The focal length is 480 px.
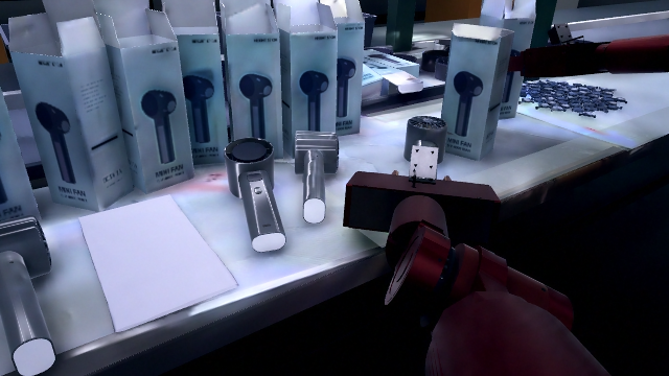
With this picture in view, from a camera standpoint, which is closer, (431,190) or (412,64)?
(431,190)

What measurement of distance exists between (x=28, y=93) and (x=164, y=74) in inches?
5.54

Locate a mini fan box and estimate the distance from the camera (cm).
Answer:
(67, 44), 47.9 cm

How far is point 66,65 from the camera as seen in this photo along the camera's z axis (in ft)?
1.572

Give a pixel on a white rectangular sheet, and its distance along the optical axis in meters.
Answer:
(139, 251), 0.479 meters

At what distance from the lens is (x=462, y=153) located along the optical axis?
0.720 metres

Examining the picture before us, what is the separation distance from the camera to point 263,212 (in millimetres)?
503

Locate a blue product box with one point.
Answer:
(481,93)

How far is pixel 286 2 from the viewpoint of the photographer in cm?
66.9

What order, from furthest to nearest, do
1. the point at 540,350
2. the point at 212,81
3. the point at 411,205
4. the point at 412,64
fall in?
the point at 412,64 → the point at 212,81 → the point at 411,205 → the point at 540,350

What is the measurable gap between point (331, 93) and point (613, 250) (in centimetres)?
162.3

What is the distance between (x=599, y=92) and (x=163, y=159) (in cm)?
92.9

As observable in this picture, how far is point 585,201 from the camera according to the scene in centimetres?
218.8

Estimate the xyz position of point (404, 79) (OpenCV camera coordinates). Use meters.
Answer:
(0.139, -0.216, 0.952)

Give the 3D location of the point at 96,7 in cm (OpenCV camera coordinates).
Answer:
(-26.7, -20.3, 53.5)

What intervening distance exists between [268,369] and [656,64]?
1.119 meters

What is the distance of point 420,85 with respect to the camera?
951 millimetres

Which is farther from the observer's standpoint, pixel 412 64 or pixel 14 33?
pixel 412 64

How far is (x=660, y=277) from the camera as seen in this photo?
1.692 meters

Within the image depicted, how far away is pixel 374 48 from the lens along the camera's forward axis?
4.268ft
